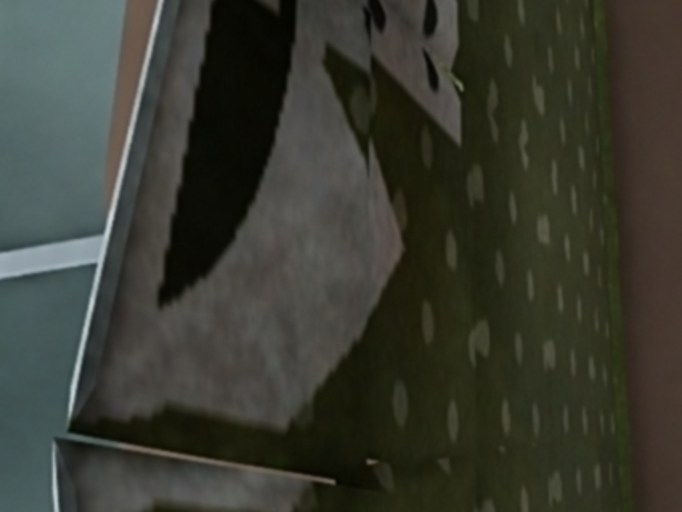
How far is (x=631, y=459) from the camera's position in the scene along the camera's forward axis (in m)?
0.527

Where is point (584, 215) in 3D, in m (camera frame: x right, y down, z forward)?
(0.084, -0.014, 0.462)

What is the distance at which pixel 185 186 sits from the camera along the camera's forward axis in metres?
0.184

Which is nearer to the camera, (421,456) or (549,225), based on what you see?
(421,456)

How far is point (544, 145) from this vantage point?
393 millimetres

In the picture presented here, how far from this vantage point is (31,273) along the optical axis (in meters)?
1.519

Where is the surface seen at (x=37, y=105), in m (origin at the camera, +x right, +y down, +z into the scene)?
(-0.357, -0.178, 1.541)

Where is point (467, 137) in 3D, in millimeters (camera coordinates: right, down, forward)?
(29, -27, 303)

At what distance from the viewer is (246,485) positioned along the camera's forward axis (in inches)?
7.43

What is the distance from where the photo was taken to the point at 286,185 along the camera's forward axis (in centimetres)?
20.8

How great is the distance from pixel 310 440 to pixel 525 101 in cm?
18.7

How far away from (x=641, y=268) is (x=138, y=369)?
0.393m

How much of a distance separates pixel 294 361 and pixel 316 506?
0.023 meters

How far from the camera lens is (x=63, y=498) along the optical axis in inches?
6.25

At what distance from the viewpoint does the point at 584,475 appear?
16.55 inches

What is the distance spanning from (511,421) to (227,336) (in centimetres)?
15.1

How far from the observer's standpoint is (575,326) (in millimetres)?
425

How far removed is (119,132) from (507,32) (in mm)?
321

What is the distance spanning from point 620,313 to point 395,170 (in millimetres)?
294
